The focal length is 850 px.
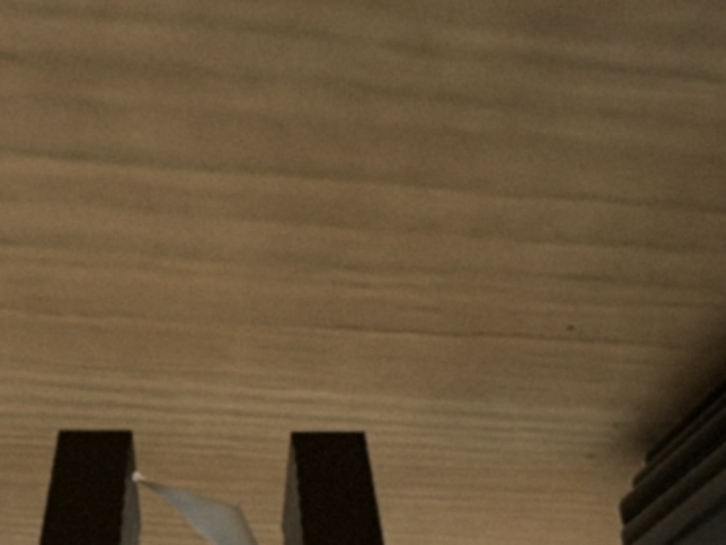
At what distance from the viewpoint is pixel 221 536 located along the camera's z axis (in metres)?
0.08

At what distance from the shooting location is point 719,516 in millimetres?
177

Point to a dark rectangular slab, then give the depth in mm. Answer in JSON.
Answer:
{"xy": [662, 477], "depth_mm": 199}

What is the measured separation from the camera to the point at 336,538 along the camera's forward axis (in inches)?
3.17

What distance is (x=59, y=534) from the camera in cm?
7.6
